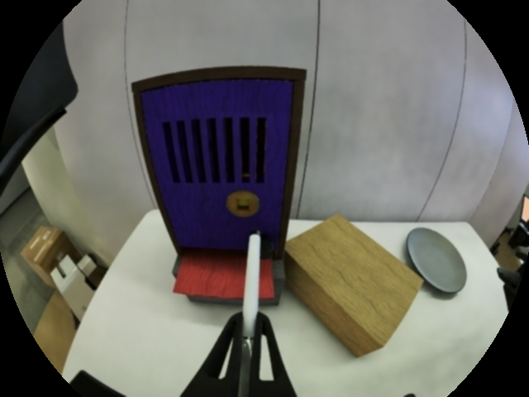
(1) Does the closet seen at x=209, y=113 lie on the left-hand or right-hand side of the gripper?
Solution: Left.
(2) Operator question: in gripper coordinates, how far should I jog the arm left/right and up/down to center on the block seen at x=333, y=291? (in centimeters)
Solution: 10.2cm right; 6.3cm down.
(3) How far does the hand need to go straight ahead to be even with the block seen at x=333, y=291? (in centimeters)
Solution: 11.4cm.
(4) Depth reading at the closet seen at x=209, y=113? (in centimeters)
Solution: 13.7cm.
